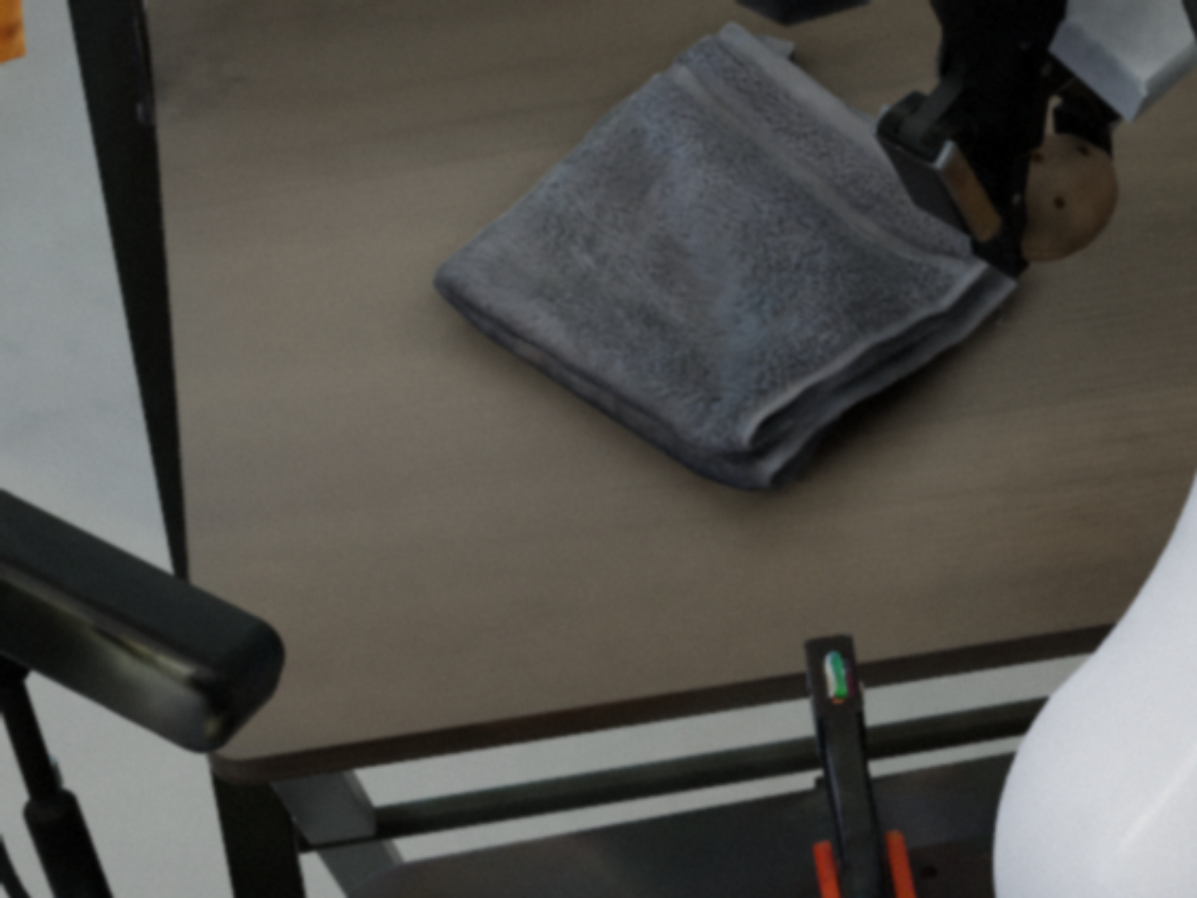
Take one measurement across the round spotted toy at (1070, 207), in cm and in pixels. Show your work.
Physical span ≈ 4.5 cm
Endpoints: (1066, 256), (1076, 135)
Span in pixels = sqrt((1076 - 1066)^2 + (256 - 135)^2) = 121 px
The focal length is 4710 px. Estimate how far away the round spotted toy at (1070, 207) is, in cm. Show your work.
Distance from the camera = focal length * physical span / span in pixels = 4710 * 4.5 / 121 = 175.2 cm
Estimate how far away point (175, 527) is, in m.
2.01
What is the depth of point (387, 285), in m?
1.83
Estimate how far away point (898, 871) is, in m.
1.51
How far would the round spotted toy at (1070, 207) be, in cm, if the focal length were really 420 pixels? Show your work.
Distance from the camera = focal length * physical span / span in pixels = 420 * 4.5 / 121 = 15.6 cm
